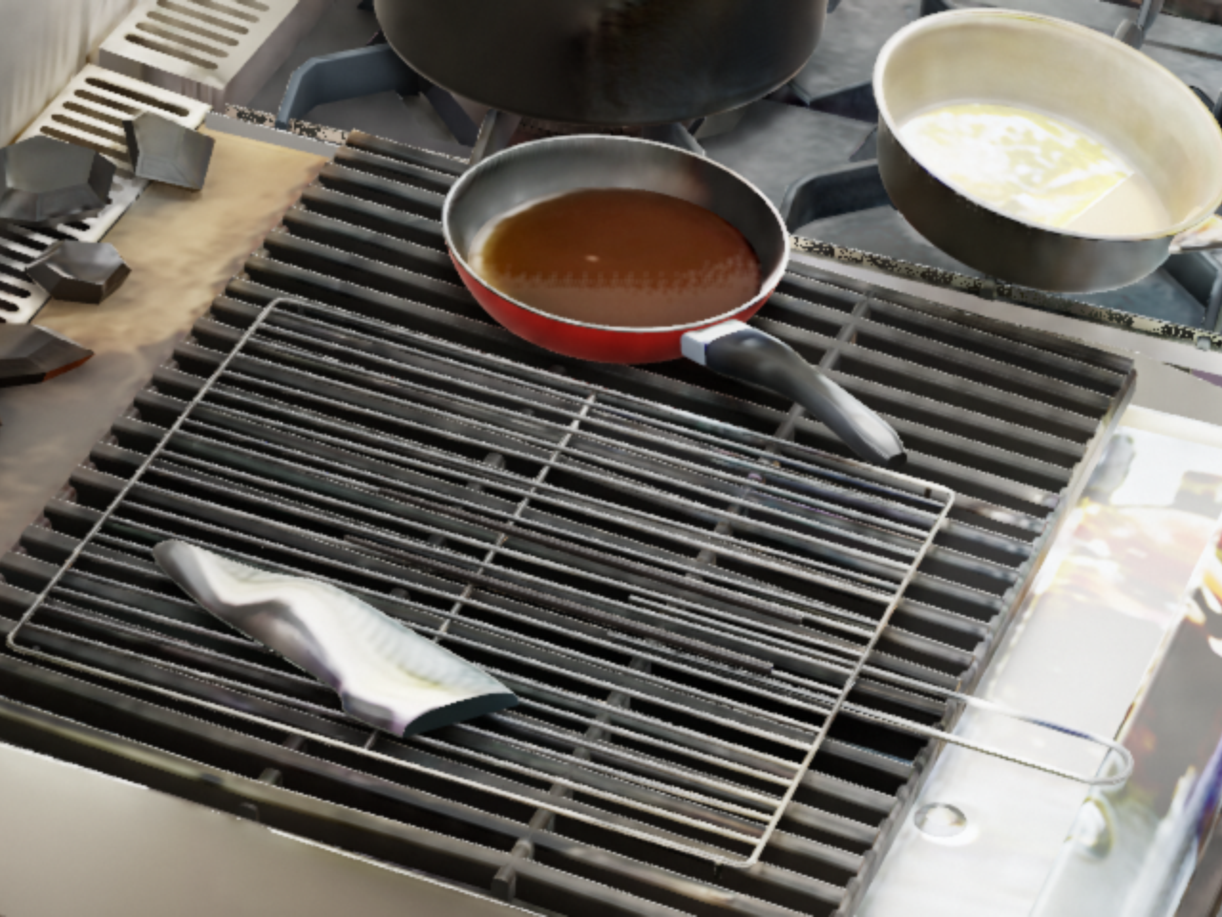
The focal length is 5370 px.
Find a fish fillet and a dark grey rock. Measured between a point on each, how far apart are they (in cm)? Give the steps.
Fish fillet: pixel (314, 629), depth: about 257.5 cm
Dark grey rock: pixel (98, 270), depth: about 285.8 cm
Difference across the image: about 22.3 cm
Depth difference = 285.8 - 257.5 = 28.3 cm
Straight-line distance = sqrt(difference across the image^2 + depth difference^2) = sqrt(22.3^2 + 28.3^2) = 36.0 cm
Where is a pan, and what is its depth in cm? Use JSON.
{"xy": [1024, 191], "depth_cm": 287.1}
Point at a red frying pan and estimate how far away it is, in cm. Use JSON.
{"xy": [699, 258], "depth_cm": 289.1}
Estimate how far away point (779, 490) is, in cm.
273.4
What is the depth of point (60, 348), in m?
2.804
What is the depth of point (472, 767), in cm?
256.8
